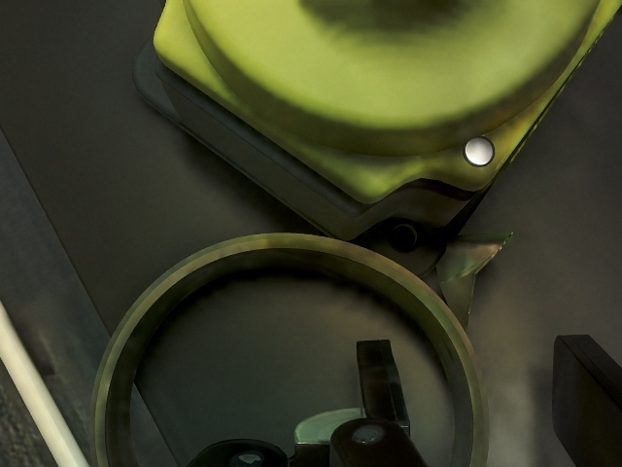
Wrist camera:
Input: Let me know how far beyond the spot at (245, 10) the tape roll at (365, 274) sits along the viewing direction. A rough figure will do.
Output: I'd say 4 centimetres.
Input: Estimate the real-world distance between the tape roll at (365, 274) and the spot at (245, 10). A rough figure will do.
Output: Around 7 centimetres.
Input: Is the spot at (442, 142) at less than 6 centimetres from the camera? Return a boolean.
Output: False
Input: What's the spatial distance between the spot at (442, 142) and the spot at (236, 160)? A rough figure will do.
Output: The distance is about 6 centimetres.
